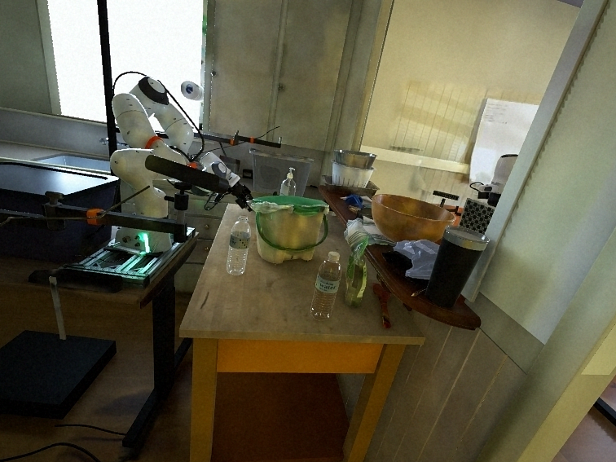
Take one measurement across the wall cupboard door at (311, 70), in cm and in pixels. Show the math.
Physical size ~ 38.3 cm
Endpoints: (281, 66), (337, 75)
Size in pixels = sqrt((337 - 281)**2 + (75 - 66)**2) = 57 px
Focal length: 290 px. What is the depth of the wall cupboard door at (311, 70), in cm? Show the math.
Distance = focal length * physical size / size in pixels = 290 * 38.3 / 57 = 194.9 cm
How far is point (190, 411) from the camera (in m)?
1.396
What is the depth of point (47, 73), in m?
1.995
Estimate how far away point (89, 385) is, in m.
1.425
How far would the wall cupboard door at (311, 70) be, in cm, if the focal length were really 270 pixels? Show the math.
Distance = focal length * physical size / size in pixels = 270 * 38.3 / 57 = 181.4 cm
